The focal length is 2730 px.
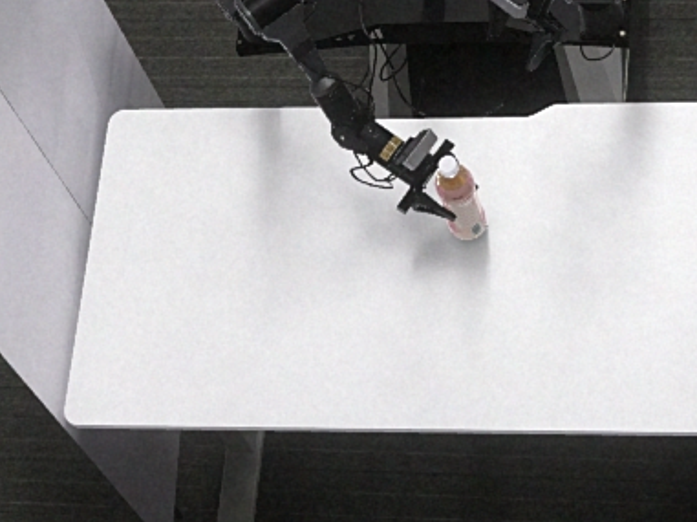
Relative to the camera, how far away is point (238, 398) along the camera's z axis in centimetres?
458.1

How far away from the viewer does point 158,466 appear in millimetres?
5173

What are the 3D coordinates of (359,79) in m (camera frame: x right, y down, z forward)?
(0.023, -0.375, 5.652)

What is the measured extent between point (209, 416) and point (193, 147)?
515 millimetres

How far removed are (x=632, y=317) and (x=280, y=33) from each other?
741mm

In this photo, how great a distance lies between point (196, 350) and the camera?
463.7cm

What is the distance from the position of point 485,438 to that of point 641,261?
2.735 feet

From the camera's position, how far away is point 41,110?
459.7 cm

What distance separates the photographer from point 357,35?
481.4 cm

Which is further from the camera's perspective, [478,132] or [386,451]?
[386,451]

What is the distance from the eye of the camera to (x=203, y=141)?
4.808 m

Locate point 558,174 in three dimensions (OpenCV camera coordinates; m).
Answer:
(0.357, -0.146, 4.626)

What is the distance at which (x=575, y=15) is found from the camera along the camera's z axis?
15.458 feet

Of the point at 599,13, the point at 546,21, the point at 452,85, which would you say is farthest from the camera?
the point at 452,85

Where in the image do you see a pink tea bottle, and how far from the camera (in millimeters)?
[463,196], 4457 millimeters

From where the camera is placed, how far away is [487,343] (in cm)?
452.3

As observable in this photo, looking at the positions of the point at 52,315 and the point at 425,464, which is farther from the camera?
the point at 425,464

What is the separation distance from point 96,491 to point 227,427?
2.912ft
